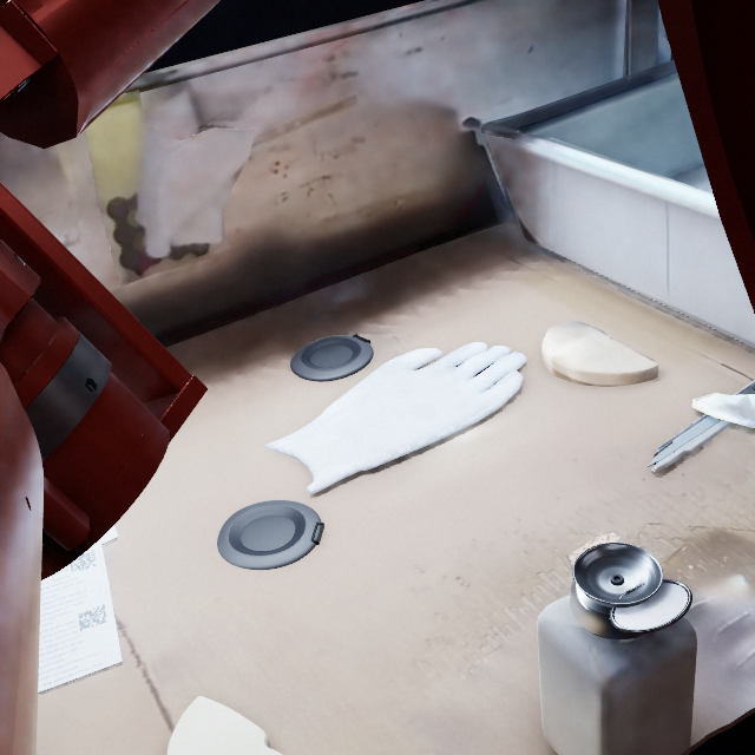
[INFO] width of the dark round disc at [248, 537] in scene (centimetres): 6.6
